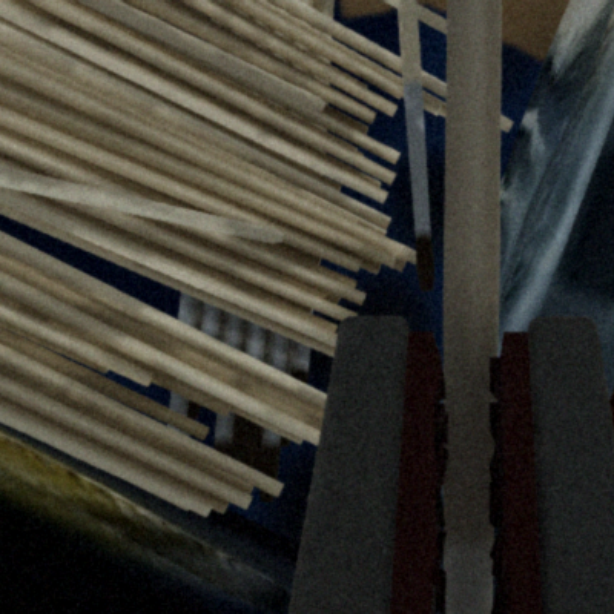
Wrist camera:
How far must I push the gripper forward so the fingertips line up with the thin beige stick seen at (306, 99) (centimeters)? No need to be exact. 16 cm
How far must the arm move sideways so the gripper is aligned with the thin beige stick seen at (306, 99) (centimeters)? No need to be exact. left: 4 cm
